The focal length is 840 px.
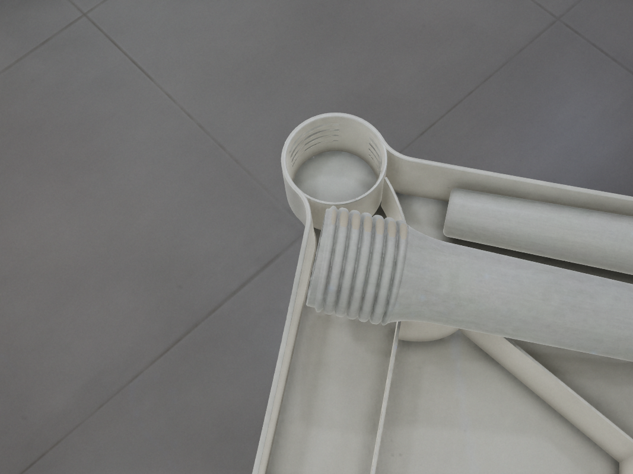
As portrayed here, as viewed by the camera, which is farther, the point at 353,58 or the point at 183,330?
the point at 353,58

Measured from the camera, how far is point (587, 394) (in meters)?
0.450

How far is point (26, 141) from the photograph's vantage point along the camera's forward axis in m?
1.422

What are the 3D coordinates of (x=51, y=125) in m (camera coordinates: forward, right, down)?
(1.436, -0.456, -0.192)

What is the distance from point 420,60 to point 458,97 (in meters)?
0.099

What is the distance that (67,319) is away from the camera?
128.5cm

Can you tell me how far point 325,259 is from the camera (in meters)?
0.389

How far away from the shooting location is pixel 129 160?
1.403 metres

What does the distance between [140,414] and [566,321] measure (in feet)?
3.050

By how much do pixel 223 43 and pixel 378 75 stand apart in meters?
0.284

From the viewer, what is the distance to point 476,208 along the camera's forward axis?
0.464m

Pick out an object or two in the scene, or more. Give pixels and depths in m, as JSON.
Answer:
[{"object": "white table leg", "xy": [581, 231], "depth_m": 0.455}]

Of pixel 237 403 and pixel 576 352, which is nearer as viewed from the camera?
pixel 576 352

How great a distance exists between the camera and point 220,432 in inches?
47.56

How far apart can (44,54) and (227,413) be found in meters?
0.741

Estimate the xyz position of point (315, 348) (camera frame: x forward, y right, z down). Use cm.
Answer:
(46.3, 0.0, 6.1)

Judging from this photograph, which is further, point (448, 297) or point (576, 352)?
point (576, 352)

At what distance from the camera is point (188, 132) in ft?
4.674
